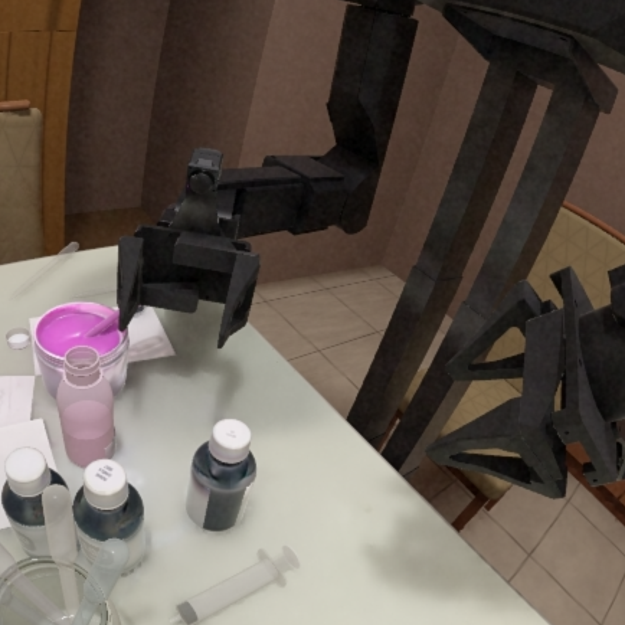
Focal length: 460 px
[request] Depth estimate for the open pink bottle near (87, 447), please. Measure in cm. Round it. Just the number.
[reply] 33
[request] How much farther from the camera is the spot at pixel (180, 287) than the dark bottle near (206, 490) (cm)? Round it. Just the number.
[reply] 9
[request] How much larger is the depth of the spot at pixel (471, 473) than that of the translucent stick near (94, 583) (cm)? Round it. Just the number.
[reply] 90
